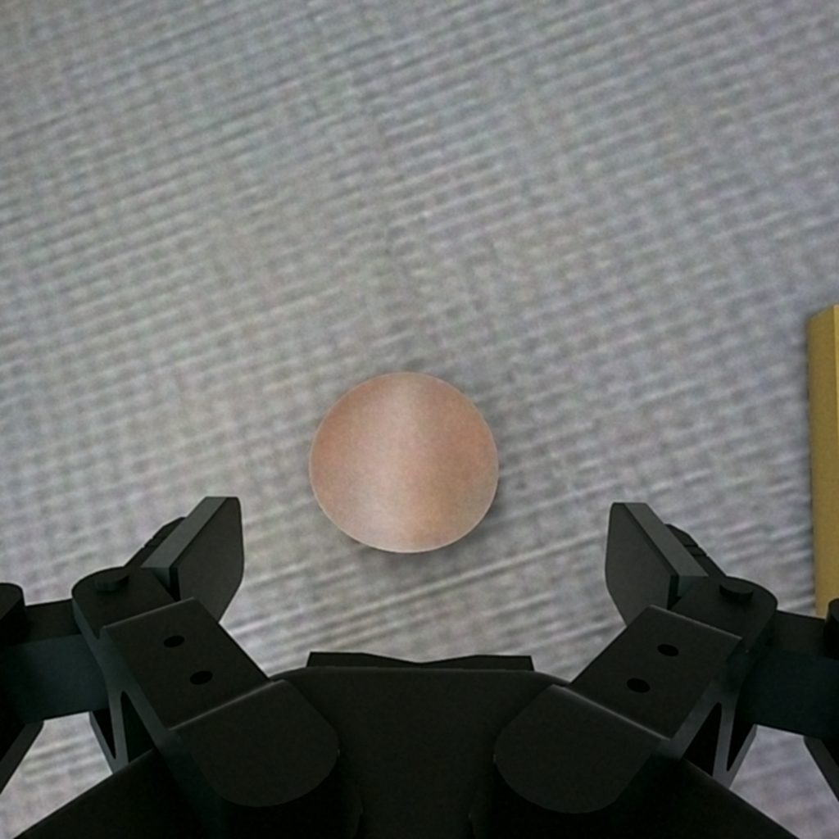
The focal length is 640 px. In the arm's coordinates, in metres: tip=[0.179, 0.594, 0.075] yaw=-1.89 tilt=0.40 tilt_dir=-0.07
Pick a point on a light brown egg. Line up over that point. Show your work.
Light brown egg: at (368, 448)
Where the gripper would land: (438, 522)
Error right in the picture ~ -0.020 m
Error up in the picture ~ 0.022 m
Picture right, in the arm's axes = (cos(yaw), sin(yaw)) = (cos(-1.89), sin(-1.89)) = (-0.314, -0.949)
Picture up, in the arm's axes = (-sin(yaw), cos(yaw)) = (0.949, -0.314)
Move = error right * picture right + error up * picture up = -0.020 * (-0.314, -0.949) + 0.022 * (0.949, -0.314) = (0.027, 0.012) m
Target = tip + move = (0.179, 0.594) + (0.027, 0.012) = (0.206, 0.606) m
Length of the move = sqrt(0.027**2 + 0.012**2) = 0.030 m
Lined up to begin with (within 0.02 m)? 0.030 >= 0.02, so no
